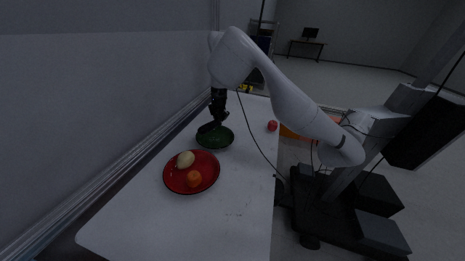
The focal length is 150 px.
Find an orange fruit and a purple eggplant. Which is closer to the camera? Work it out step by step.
Orange fruit: at (195, 175), depth: about 59.3 cm
Purple eggplant: at (212, 123), depth: about 74.6 cm
Depths: 59.3 < 74.6
Closer: orange fruit
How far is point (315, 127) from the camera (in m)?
0.355
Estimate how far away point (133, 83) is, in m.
0.733
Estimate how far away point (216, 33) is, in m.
0.532
